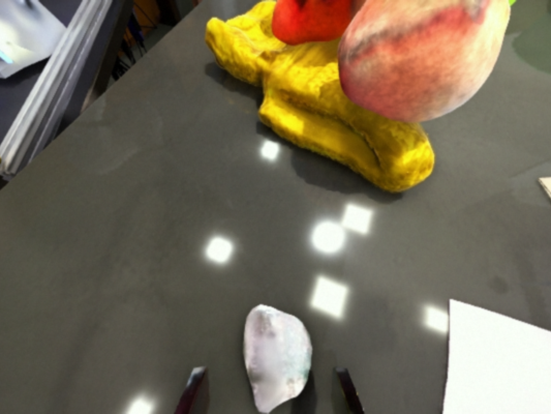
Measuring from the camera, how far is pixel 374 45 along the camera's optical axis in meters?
0.102

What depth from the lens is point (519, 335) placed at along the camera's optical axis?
13.2 centimetres

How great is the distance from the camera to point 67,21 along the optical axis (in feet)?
1.295

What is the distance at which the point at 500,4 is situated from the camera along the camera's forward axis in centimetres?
9.3

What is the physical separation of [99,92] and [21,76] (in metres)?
0.109

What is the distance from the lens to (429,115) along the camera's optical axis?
4.81 inches

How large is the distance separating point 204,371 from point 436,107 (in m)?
0.185

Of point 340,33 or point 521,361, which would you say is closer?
point 521,361

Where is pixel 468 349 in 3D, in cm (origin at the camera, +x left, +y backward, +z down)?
(-12.4, -12.9, 9.2)

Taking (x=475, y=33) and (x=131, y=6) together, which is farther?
(x=131, y=6)

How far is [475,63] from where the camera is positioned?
99 mm

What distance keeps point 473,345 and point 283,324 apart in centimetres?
12.4

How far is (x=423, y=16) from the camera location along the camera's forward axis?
92 millimetres

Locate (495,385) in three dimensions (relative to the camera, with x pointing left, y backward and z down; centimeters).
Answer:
(-13.3, -12.2, 10.9)

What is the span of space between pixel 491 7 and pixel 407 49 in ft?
0.120

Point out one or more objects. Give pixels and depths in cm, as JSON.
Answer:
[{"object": "whitish crumpled scrap", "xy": [272, 337], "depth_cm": 12.3}]

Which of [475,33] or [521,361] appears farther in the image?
[521,361]

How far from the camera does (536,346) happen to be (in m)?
0.130
